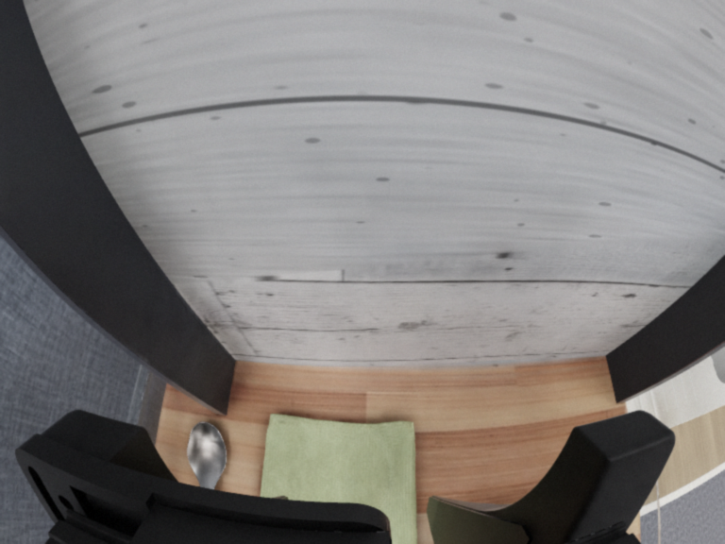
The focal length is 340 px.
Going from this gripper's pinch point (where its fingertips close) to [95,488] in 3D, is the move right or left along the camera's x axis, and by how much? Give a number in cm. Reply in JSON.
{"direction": "left", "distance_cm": 3.3}

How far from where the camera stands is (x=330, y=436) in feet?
0.697

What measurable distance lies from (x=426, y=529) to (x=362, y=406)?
0.103 m

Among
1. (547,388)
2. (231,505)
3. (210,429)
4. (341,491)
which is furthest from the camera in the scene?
(547,388)

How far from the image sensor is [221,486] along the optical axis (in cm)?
19.3

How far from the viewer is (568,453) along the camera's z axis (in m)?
0.045

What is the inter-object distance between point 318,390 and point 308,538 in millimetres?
221

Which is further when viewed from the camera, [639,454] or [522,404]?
[522,404]

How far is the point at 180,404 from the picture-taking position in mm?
226

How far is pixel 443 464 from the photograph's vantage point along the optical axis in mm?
207

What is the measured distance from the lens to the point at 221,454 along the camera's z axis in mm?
205

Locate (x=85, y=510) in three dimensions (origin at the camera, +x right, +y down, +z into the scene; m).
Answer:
(-0.042, 0.036, 0.029)

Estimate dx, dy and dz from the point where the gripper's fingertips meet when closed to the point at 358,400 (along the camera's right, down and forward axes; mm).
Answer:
(-1, -12, 108)

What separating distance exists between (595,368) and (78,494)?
13.12 inches

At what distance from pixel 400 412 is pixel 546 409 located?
0.390 feet

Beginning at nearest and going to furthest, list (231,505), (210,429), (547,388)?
(231,505), (210,429), (547,388)

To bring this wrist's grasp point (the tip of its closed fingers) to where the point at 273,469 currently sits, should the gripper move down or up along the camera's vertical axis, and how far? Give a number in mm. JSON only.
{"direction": "down", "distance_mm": 28}

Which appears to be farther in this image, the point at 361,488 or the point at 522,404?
the point at 522,404

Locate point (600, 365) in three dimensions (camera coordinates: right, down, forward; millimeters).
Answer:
(216, 85, 244)

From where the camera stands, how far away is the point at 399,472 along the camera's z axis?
0.196m

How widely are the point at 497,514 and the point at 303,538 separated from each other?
6.5 centimetres

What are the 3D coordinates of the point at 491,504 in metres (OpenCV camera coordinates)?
(0.041, 0.073, 0.083)

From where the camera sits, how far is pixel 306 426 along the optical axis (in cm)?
21.5

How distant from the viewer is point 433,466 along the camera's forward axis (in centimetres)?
20.7

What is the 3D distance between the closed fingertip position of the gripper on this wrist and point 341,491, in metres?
0.075

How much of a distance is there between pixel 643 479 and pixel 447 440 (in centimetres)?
19.9

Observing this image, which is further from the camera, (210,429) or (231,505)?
(210,429)
